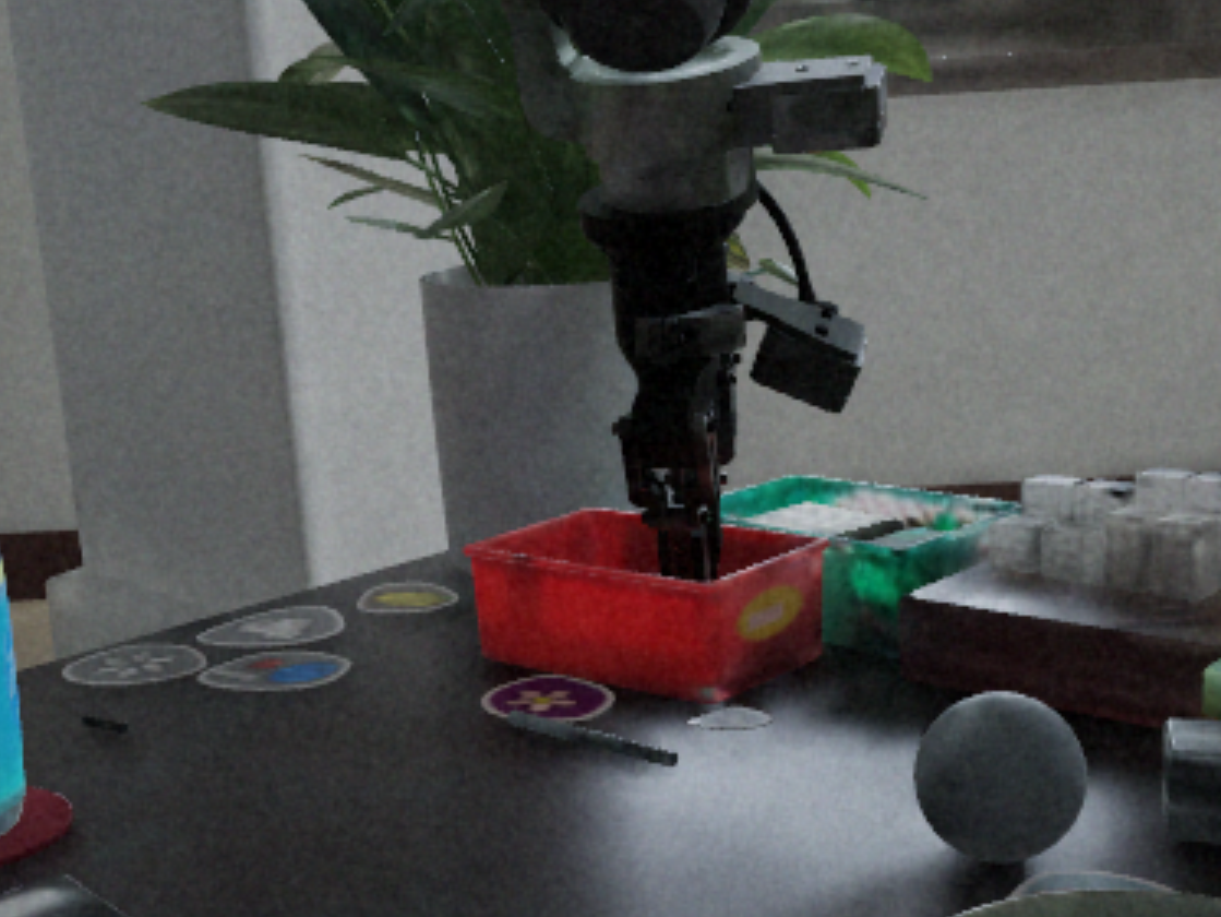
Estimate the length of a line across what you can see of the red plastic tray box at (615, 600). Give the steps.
Real size ≈ 15.8 cm
Opposite edges: (475, 582), (820, 627)
Size in pixels = √((820 - 475)² + (627 - 582)²) = 348 px
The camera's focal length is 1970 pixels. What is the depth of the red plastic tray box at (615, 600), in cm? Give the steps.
Distance = focal length × real size / size in pixels = 1970 × 15.8 / 348 = 89.4 cm
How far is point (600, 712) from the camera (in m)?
0.831
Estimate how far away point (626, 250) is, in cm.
78.6
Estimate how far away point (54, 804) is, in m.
0.759
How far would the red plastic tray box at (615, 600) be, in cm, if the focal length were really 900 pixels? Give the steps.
Distance = focal length × real size / size in pixels = 900 × 15.8 / 348 = 40.9 cm
